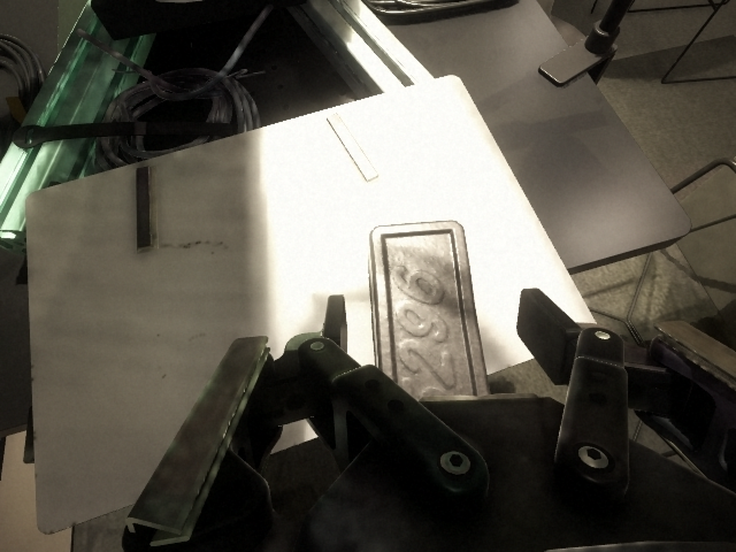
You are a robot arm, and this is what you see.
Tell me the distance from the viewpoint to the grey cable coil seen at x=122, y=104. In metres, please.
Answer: About 0.313m from the camera.
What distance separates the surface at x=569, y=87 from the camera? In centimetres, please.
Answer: 34.9cm.
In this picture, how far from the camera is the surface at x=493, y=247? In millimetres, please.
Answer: Approximately 232mm.
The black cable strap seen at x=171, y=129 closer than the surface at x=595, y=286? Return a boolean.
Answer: True
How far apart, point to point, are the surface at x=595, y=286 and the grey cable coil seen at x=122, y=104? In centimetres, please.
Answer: It's about 134.3cm.
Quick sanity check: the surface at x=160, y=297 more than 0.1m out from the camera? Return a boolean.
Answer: True
